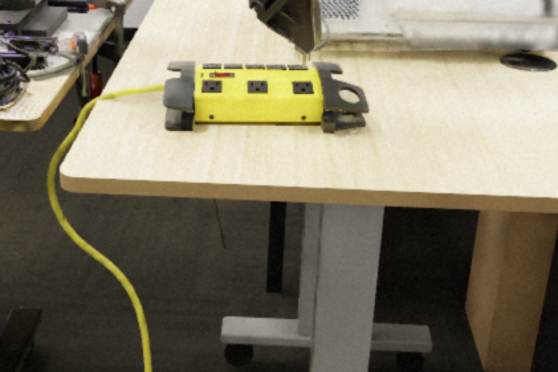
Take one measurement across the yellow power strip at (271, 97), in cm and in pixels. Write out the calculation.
True size ≈ 25.0 cm
Endpoints: (163, 96), (365, 98)
Size in pixels = √((365 - 163)² + (98 - 96)²) = 202 px
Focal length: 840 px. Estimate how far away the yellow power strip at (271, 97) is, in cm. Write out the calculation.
Depth = focal length × true size / size in pixels = 840 × 25.0 / 202 = 104.0 cm
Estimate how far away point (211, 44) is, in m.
1.342
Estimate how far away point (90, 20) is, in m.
1.443
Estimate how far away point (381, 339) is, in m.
1.865
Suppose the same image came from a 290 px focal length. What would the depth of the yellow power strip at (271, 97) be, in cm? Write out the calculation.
Depth = focal length × true size / size in pixels = 290 × 25.0 / 202 = 35.9 cm
